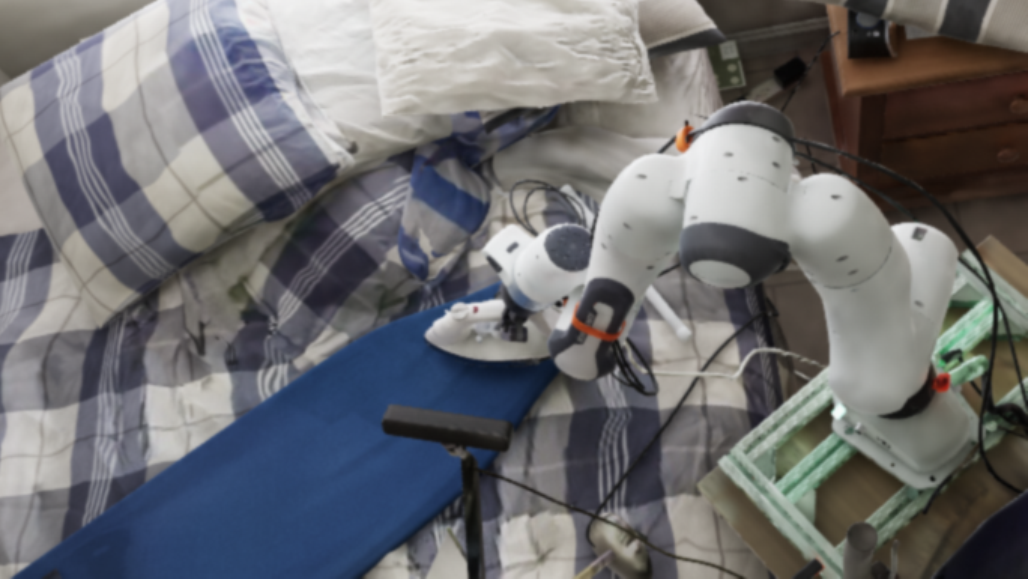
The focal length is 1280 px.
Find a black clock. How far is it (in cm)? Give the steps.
Pixel: (882, 38)
Edge pixels: (847, 33), (895, 33)
Size in the image = 895 - 847 = 48 px
True size ≈ 8.7 cm
Depth = focal length × true size / size in the image = 1280 × 8.7 / 48 = 232.0 cm
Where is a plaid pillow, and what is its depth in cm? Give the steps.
Pixel: (160, 145)
Edge pixels: (37, 214), (293, 73)
Size in the image = √((293 - 37)² + (214 - 73)²) = 292 px
True size ≈ 54.2 cm
Depth = focal length × true size / size in the image = 1280 × 54.2 / 292 = 237.6 cm
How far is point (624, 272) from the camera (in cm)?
157.6
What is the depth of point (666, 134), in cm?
233.8
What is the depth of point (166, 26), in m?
2.20
